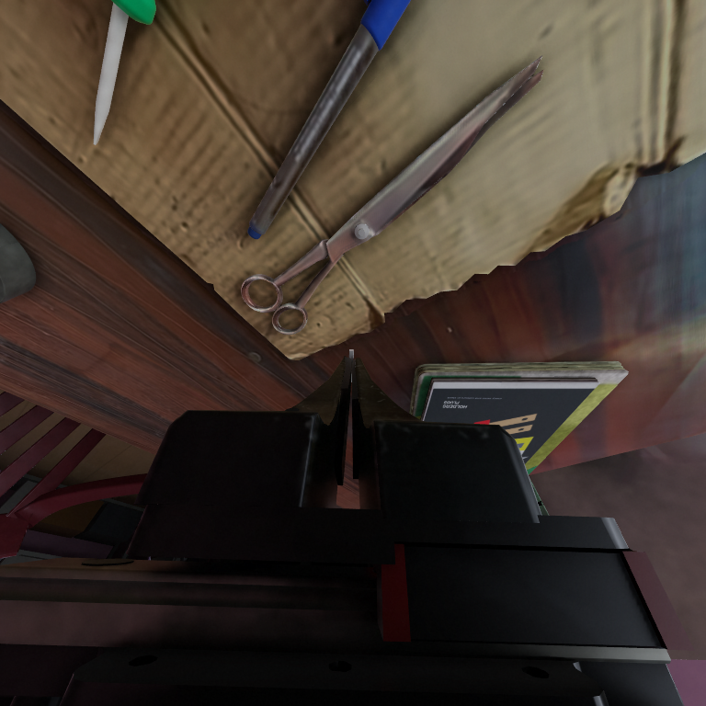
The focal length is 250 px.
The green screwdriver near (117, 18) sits 9 cm from the camera.
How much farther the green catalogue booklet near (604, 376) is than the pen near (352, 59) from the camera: 11 cm.
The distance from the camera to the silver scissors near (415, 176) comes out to 12 cm.
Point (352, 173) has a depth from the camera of 13 cm.
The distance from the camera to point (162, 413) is 27 cm.
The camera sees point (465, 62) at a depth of 10 cm.
